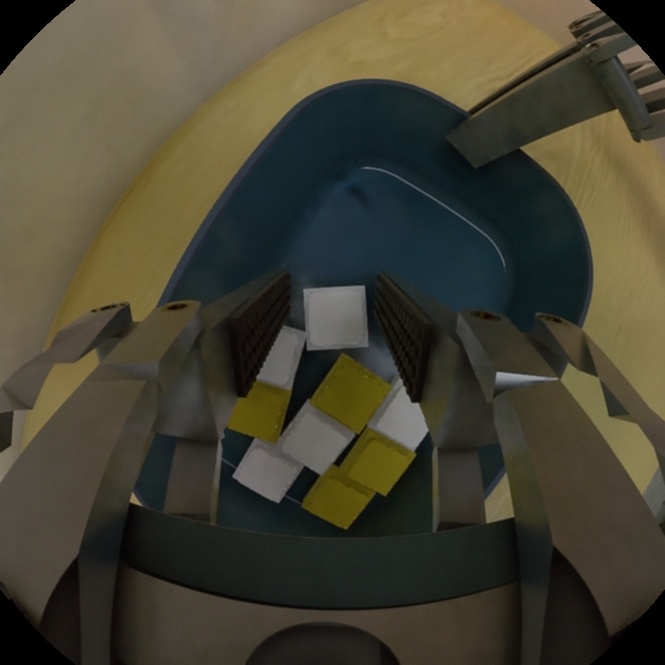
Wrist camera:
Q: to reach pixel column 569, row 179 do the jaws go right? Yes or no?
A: Yes
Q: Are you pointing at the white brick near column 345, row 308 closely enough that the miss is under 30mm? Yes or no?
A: Yes
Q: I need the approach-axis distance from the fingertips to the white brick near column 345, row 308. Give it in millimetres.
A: 8
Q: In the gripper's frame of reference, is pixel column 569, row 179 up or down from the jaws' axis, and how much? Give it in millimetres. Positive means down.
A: -90
